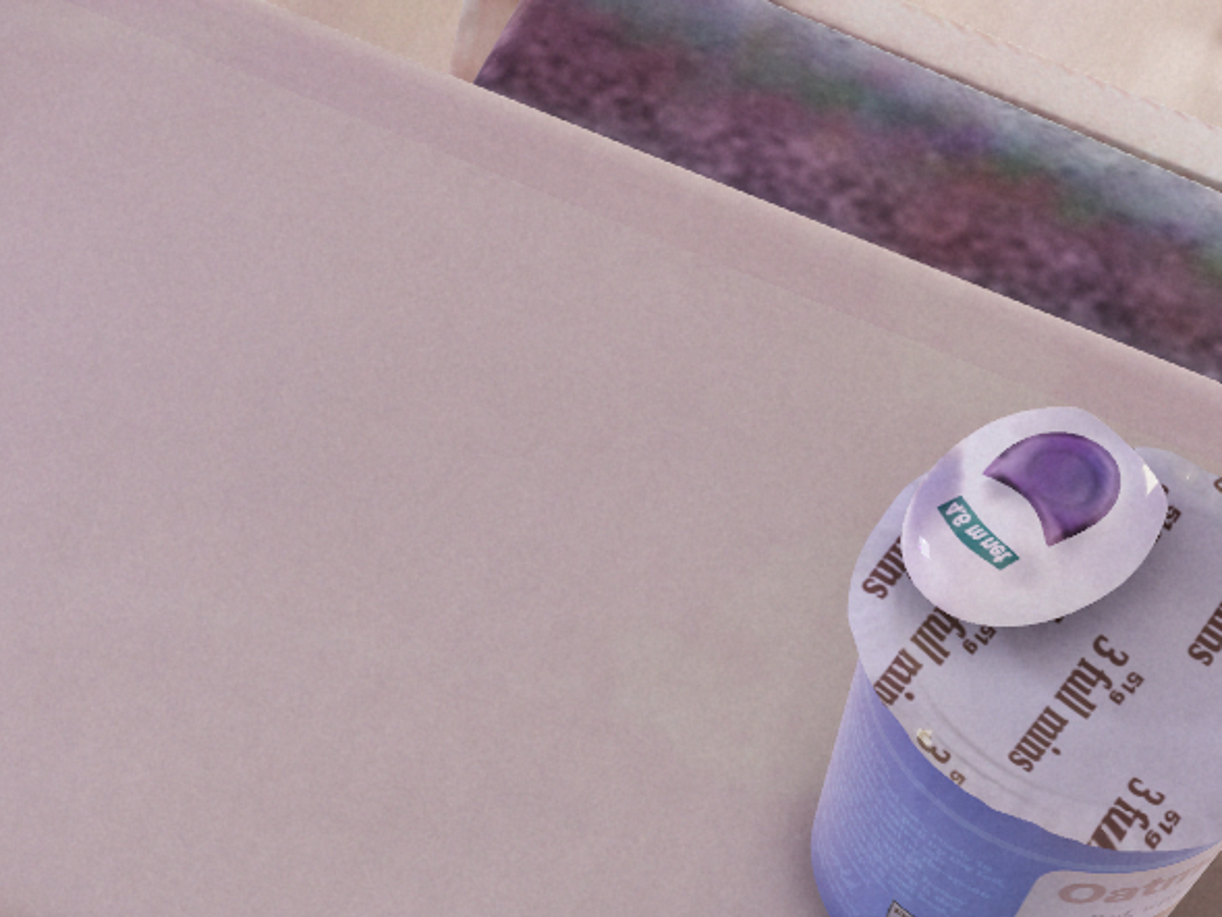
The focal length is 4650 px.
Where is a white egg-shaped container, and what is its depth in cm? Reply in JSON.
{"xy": [1019, 501], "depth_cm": 87.6}
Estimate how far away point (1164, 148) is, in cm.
153.4
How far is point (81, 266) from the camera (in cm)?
101.6
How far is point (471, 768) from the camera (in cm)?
96.1
